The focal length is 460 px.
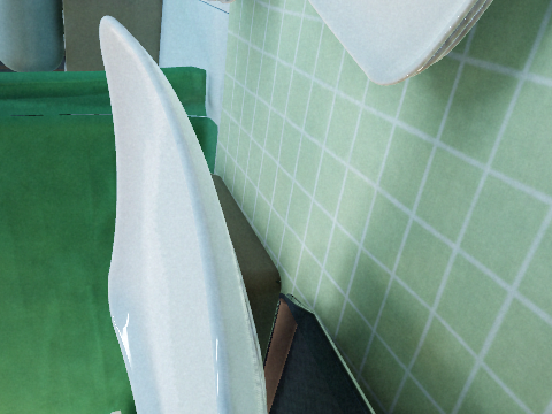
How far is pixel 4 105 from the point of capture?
57.2 cm

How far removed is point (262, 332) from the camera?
0.491 meters

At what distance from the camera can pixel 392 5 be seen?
0.851ft

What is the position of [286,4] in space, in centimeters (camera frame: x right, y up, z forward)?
(1.0, 19.3, 43.4)

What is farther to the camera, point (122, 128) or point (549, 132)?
point (122, 128)

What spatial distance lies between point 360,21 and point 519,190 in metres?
0.139

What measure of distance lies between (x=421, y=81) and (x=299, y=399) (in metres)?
0.317

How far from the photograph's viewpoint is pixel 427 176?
0.909 ft

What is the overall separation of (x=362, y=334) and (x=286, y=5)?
306mm

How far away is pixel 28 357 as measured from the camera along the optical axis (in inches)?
29.18

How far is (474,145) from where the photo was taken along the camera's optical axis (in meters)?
0.244

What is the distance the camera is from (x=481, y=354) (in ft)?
0.810

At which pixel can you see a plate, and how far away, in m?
(177, 253), 0.201 m

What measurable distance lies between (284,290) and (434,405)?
21.2 cm

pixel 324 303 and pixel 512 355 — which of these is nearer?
pixel 512 355

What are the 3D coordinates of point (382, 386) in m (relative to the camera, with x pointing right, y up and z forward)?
(0.077, -0.129, 0.328)

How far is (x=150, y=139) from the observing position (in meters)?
0.236

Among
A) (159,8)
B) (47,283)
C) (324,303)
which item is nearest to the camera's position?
(324,303)
